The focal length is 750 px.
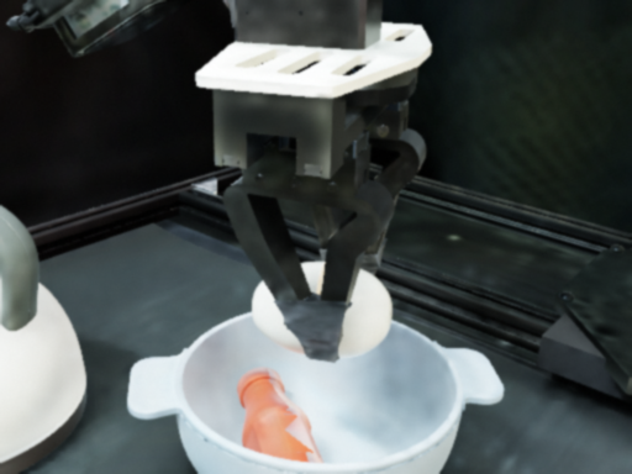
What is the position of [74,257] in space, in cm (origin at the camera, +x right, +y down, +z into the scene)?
(-17.3, 1.5, 53.4)

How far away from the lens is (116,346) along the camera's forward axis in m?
0.428

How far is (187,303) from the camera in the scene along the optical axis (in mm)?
480

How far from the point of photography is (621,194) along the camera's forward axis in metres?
0.629

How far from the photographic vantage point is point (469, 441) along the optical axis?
364 mm

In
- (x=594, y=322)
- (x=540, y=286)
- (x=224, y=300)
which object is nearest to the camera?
(x=594, y=322)

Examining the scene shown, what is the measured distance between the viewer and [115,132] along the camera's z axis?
0.577 meters

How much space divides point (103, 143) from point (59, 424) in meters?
0.282

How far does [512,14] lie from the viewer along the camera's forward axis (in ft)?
1.970

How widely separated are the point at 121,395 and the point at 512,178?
424mm

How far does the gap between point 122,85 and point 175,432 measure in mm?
308

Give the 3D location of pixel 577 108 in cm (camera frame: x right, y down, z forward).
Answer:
(21.4, -10.6, 61.1)

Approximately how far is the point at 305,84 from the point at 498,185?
0.517 metres

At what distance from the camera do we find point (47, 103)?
0.524m

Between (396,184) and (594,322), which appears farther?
(594,322)

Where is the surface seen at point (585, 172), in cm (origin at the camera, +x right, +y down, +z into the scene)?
(22.9, -5.5, 63.5)

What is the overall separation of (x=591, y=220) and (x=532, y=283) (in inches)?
5.89

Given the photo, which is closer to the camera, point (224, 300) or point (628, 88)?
point (224, 300)

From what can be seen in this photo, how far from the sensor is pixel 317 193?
0.780 feet

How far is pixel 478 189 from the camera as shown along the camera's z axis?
699mm

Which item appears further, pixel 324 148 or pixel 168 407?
pixel 168 407

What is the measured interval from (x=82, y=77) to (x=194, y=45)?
111mm

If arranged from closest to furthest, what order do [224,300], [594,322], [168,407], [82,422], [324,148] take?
[324,148] → [168,407] → [82,422] → [594,322] → [224,300]
